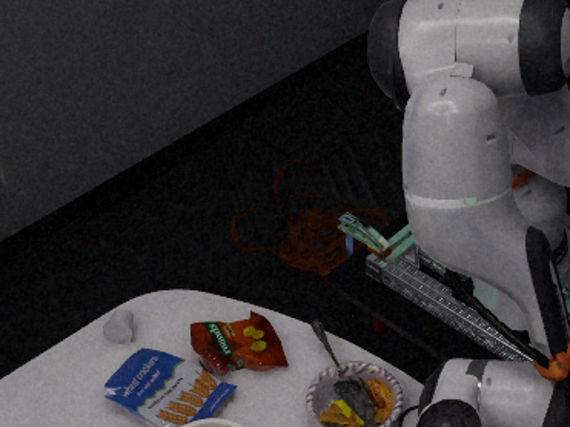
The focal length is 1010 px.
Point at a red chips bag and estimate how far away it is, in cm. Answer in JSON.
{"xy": [237, 354], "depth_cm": 163.8}
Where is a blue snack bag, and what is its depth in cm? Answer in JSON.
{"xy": [166, 381], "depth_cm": 162.6}
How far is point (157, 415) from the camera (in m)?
1.565
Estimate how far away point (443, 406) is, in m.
1.044
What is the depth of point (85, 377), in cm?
166.5
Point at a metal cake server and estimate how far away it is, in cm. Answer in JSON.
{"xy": [358, 407], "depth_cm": 156.2}
